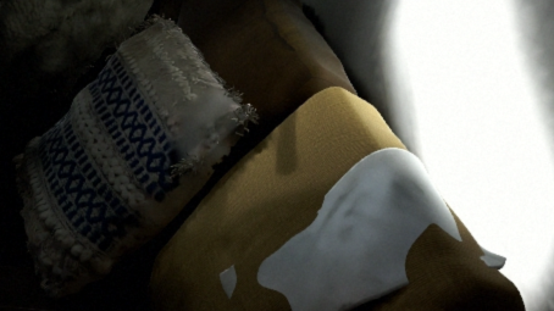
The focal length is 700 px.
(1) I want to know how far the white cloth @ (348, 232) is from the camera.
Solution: 34.2 inches
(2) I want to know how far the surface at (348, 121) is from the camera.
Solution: 41.3 inches
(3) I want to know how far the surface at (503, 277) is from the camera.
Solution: 32.5 inches
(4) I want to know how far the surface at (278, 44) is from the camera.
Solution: 52.0 inches
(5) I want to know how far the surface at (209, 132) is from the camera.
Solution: 45.0 inches
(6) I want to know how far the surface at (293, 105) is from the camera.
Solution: 47.8 inches
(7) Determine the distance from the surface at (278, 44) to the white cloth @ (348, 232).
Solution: 21.8 inches
